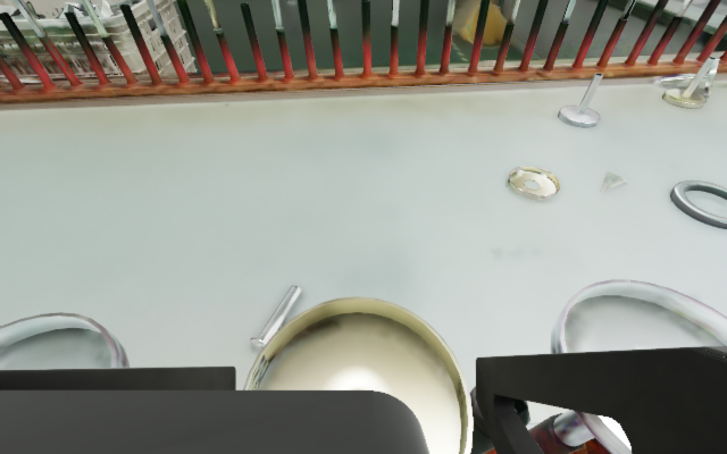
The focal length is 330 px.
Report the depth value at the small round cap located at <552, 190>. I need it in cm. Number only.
44.5
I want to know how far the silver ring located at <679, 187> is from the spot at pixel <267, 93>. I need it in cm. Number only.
67.7
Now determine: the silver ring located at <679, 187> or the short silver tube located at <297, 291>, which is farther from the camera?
silver ring
